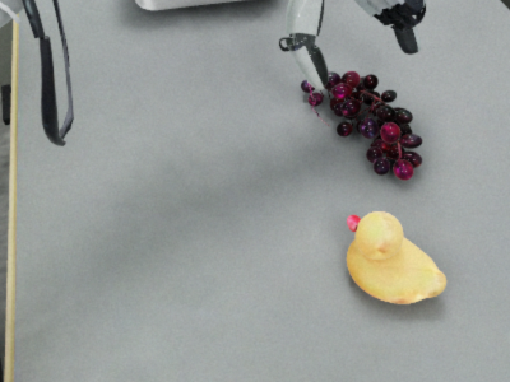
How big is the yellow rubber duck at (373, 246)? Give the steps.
Real size ≈ 8.7 cm
Edges: (348, 217), (418, 300)
Size in pixels = √((418 − 348)² + (300 − 217)²) = 109 px
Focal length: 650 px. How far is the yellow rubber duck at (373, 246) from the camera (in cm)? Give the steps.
Depth = focal length × real size / size in pixels = 650 × 8.7 / 109 = 51.9 cm
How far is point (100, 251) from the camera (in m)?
0.619
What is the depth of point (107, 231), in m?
0.635
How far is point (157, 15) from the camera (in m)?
0.880
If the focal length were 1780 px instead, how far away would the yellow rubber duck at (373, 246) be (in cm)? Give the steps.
Depth = focal length × real size / size in pixels = 1780 × 8.7 / 109 = 142.1 cm
